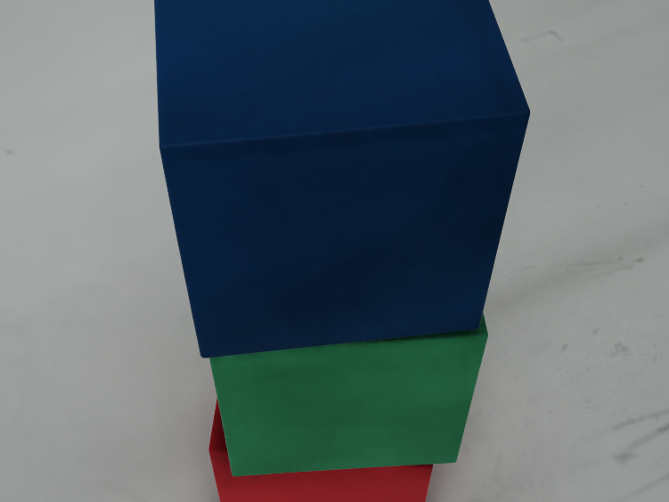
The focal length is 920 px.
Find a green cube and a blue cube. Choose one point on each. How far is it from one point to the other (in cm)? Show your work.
Green cube: pixel (416, 399), depth ~ 17.9 cm
Blue cube: pixel (329, 48), depth ~ 13.1 cm
Offset in the image plane ~ 5.7 cm
Depth offset = 17.9 - 13.1 = 4.8 cm
Distance = sqrt(offset in the image plane**2 + depth offset**2) = sqrt(5.7**2 + 4.8**2) = 7.5 cm
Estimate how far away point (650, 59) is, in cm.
36.1
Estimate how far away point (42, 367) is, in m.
0.279
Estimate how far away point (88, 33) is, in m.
0.374
